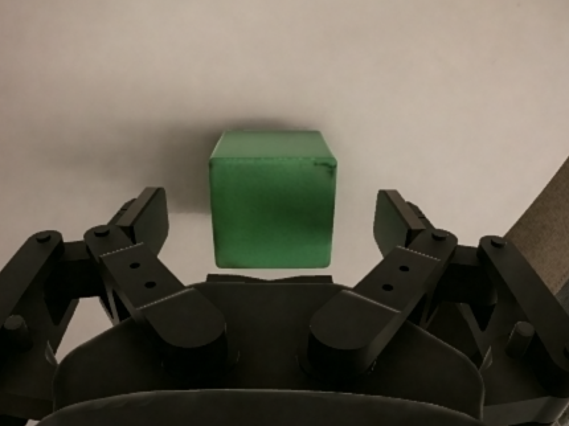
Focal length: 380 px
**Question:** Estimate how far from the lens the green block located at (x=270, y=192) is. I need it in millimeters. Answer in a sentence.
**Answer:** The green block located at (x=270, y=192) has a depth from the camera of 138 mm.

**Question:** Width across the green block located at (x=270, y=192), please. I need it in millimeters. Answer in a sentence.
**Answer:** The green block located at (x=270, y=192) is roughly 46 mm across.

